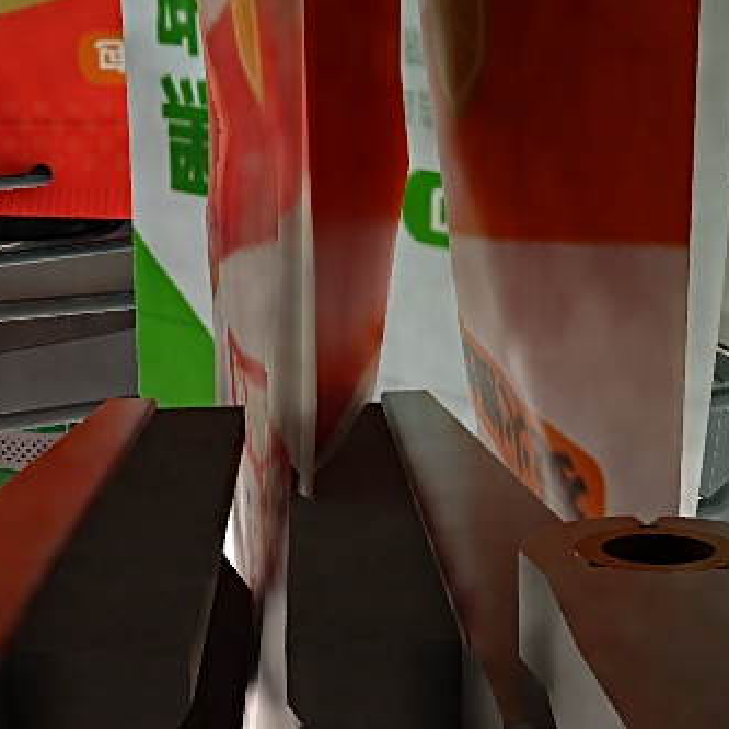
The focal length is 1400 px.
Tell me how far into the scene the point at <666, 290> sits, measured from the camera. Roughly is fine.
Roughly 9 centimetres from the viewpoint.
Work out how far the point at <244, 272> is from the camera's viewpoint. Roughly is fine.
Around 13 centimetres.
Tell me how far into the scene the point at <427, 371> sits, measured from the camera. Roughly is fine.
Around 27 centimetres.
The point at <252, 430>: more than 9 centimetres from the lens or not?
Yes.
